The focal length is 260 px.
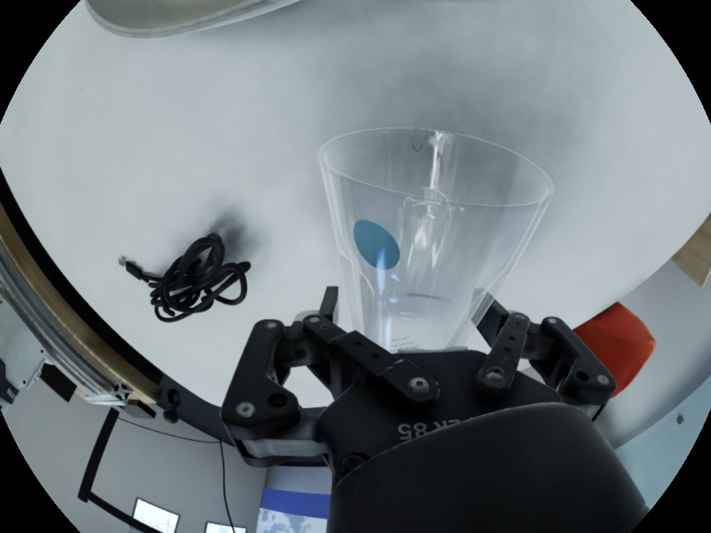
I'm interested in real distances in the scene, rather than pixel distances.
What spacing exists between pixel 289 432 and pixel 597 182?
0.789 ft

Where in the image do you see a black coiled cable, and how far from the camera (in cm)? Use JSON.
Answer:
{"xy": [164, 285], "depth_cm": 15.8}

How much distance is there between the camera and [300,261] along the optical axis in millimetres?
187

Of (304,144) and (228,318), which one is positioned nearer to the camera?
(304,144)

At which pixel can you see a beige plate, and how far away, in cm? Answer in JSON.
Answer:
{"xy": [262, 5], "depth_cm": 6.1}

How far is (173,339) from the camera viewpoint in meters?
0.263

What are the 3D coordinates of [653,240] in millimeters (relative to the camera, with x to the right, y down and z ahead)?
(322, -28, 152)

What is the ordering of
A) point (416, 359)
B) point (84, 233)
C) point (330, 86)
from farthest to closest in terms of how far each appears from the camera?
point (84, 233)
point (330, 86)
point (416, 359)

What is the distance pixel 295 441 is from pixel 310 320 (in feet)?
0.184

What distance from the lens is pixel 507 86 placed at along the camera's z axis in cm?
10.8

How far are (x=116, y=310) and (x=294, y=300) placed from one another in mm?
271

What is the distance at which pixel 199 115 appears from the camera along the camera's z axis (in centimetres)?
12.4

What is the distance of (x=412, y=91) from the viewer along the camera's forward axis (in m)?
0.117

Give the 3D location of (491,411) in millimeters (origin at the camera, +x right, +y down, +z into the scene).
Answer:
(41, 44, 64)

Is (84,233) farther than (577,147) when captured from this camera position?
Yes

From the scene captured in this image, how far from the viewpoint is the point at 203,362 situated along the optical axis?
288 mm

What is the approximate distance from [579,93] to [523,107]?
0.050 metres

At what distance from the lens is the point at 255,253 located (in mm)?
184

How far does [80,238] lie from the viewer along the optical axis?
178 mm
